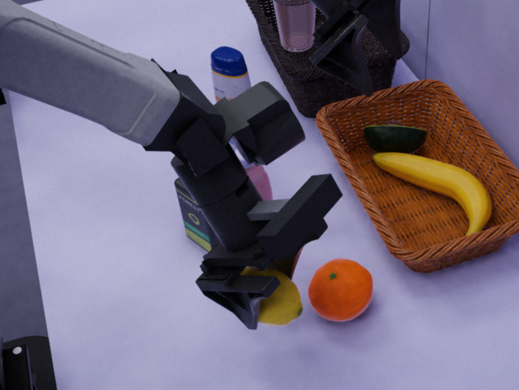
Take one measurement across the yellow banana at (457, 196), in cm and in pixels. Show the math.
Actual size ≈ 14.4 cm
Edge pixels: (404, 153), (488, 221)
Size in the image = sqrt((488 - 404)^2 + (221 - 153)^2) = 108 px
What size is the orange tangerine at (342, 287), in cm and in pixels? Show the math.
Actual size ≈ 7.1 cm
Edge pixels: (325, 318), (356, 262)
Size in the image = sqrt((356 - 325)^2 + (318 - 262)^2) = 64 px
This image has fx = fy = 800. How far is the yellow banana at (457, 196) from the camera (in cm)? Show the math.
Distance = focal length * actual size / size in the image = 800 * 14.4 / 108 = 106.7 cm
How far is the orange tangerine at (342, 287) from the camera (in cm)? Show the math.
Distance = focal length * actual size / size in the image = 800 * 7.1 / 64 = 88.8 cm
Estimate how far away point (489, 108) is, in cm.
105.2
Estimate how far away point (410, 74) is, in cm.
124.5
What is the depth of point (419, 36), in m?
1.203
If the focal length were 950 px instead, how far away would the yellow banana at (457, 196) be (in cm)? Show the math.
Distance = focal length * actual size / size in the image = 950 * 14.4 / 108 = 126.7 cm
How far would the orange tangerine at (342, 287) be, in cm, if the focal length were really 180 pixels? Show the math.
Distance = focal length * actual size / size in the image = 180 * 7.1 / 64 = 20.0 cm
